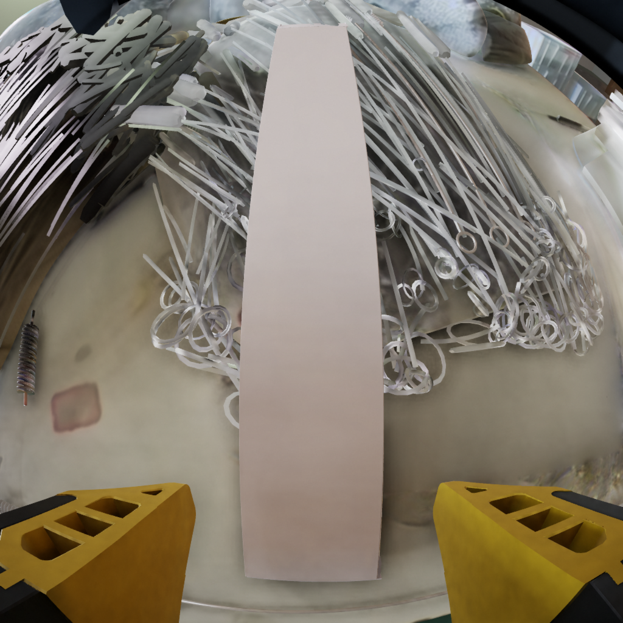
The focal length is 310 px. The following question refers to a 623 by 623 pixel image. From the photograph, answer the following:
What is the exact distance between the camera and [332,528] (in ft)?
0.30

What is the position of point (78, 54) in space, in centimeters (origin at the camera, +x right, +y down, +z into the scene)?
(-16.0, -17.6, 11.9)

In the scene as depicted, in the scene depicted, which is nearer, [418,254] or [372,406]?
[372,406]

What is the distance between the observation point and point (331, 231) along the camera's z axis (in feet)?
0.38

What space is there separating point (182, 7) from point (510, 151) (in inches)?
22.61

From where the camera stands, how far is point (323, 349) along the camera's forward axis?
107 mm

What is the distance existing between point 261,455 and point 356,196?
10.5 cm

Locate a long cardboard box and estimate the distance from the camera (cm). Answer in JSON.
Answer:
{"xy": [333, 442], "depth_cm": 9.9}

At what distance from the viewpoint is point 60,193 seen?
15.9cm

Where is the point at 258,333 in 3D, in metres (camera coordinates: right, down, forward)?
(-0.019, 0.008, 0.109)

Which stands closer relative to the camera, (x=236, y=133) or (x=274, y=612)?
(x=274, y=612)

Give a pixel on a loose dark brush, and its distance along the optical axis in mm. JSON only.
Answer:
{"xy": [33, 331], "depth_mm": 135}

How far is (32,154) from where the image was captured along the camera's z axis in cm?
13.2

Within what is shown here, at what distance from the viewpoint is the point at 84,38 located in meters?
0.12

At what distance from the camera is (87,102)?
0.14 meters

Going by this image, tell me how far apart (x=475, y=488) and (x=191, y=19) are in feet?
2.14

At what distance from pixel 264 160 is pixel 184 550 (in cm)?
14.8

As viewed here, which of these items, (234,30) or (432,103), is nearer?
(432,103)

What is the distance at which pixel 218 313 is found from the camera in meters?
0.12
